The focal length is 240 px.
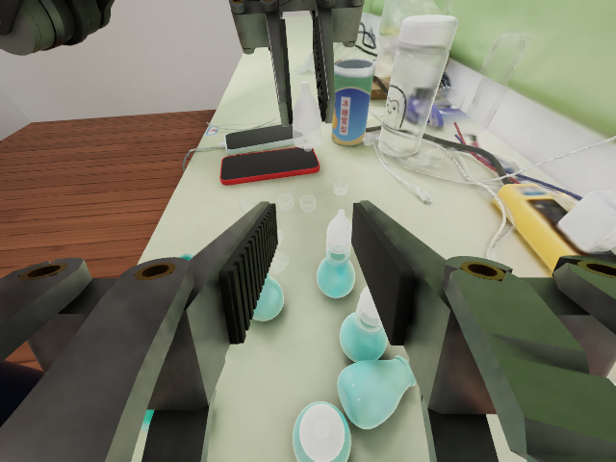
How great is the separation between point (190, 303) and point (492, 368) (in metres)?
0.041

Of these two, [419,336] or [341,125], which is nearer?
[419,336]

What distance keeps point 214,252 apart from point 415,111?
0.379 metres

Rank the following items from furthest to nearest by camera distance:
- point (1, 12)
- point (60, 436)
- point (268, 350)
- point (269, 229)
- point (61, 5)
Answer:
1. point (61, 5)
2. point (1, 12)
3. point (268, 350)
4. point (269, 229)
5. point (60, 436)

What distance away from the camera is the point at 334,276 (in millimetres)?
207

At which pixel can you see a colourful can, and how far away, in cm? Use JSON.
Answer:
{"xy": [348, 103], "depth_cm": 37.6}

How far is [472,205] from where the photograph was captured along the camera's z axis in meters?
0.313

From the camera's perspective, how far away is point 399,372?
165 millimetres

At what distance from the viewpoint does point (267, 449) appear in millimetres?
160

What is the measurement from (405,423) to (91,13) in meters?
0.573

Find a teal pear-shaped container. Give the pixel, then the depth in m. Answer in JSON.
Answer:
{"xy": [370, 403], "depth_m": 0.145}

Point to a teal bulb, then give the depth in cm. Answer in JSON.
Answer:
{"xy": [341, 283], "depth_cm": 20.9}

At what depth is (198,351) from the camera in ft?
0.136

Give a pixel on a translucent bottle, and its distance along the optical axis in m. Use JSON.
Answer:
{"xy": [415, 87], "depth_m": 0.320}

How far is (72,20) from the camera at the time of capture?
29.6cm

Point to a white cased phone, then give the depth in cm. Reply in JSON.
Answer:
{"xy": [251, 142], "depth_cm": 43.5}

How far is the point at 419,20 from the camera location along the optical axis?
0.280 metres

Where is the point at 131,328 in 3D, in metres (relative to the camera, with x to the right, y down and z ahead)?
(-0.020, 0.011, 0.028)

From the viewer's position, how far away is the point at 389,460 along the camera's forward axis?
0.504 ft

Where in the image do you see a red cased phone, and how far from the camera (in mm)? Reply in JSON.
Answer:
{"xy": [269, 169], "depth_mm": 372}

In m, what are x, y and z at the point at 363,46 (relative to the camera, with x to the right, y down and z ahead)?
(0.231, -0.770, 0.991)

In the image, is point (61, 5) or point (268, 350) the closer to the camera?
point (268, 350)
